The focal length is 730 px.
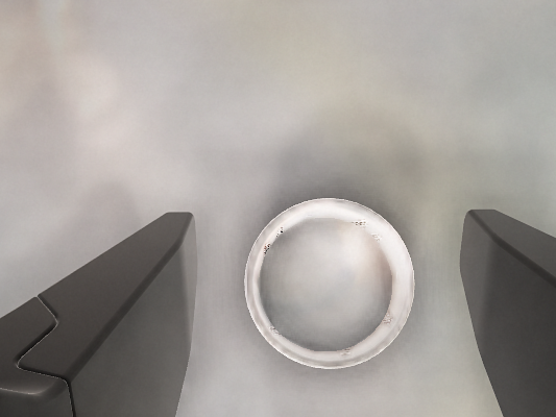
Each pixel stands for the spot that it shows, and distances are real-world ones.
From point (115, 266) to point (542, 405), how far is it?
0.170 feet

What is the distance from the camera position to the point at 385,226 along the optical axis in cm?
12.3

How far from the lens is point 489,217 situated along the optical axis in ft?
0.338

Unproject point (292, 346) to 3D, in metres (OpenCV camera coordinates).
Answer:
(0.003, 0.024, 0.127)

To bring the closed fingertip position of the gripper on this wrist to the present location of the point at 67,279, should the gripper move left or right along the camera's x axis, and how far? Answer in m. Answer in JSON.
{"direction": "left", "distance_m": 0.031}

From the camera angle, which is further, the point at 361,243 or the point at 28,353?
the point at 361,243

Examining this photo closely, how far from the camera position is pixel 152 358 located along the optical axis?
0.275 feet

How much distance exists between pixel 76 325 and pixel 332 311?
0.072 meters

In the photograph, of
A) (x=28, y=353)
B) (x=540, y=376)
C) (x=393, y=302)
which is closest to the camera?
(x=28, y=353)

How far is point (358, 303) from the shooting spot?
0.135 metres

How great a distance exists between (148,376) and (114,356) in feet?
0.042

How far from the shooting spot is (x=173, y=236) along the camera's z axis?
96mm

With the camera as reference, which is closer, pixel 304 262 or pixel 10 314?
pixel 10 314

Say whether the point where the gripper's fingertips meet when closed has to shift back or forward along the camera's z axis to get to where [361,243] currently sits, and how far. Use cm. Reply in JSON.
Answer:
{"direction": "forward", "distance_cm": 2.4}

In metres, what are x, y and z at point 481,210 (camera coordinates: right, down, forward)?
(0.030, 0.000, 0.107)

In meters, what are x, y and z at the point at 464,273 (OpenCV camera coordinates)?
(0.028, 0.010, 0.109)

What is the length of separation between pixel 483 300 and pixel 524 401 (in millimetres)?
15

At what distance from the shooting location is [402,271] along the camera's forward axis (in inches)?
4.93

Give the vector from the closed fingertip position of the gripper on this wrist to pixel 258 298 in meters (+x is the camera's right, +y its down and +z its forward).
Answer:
(-0.011, 0.011, 0.018)

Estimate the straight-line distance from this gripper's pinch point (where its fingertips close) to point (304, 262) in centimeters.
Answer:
2.4

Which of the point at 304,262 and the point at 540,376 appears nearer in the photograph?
the point at 540,376

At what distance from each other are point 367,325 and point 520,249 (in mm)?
49

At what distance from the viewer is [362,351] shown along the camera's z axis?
0.122 m

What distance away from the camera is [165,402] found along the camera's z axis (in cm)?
9.0

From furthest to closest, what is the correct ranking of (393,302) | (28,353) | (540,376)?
(393,302) > (540,376) > (28,353)

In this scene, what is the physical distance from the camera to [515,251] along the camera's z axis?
0.293 feet
